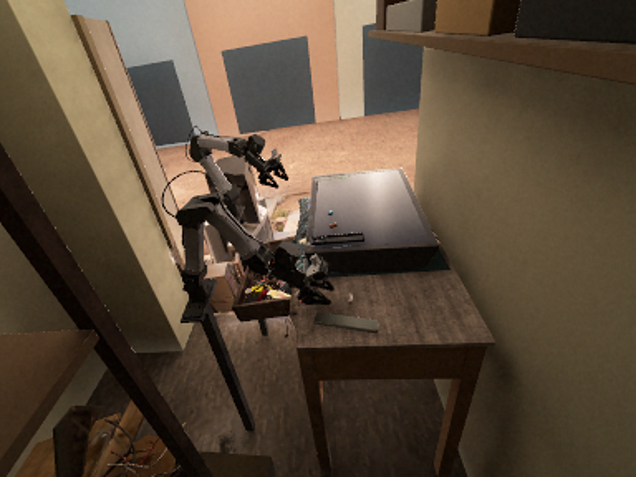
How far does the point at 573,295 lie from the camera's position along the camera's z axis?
2.396 feet

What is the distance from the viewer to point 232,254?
8.934 ft

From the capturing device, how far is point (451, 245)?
1388mm

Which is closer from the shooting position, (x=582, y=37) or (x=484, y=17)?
(x=582, y=37)

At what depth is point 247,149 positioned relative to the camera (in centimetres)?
136.6

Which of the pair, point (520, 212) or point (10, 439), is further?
point (520, 212)

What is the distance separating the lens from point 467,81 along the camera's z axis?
1106 millimetres

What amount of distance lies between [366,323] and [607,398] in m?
0.520

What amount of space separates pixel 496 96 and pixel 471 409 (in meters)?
1.146

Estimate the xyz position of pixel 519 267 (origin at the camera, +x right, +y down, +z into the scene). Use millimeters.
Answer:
(524, 77, 918)

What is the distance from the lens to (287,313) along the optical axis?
4.160 feet

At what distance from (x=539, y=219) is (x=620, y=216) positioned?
21.3cm

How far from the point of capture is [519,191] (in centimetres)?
88.5

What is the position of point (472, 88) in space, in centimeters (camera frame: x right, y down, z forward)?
(47.8, -47.4, 107.7)

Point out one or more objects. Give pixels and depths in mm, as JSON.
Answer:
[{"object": "long dark gray tray", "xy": [355, 239], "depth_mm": 1220}]

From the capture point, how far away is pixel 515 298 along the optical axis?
3.111 feet

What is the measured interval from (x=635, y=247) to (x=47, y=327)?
89.66 inches

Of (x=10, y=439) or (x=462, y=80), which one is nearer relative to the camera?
(x=10, y=439)
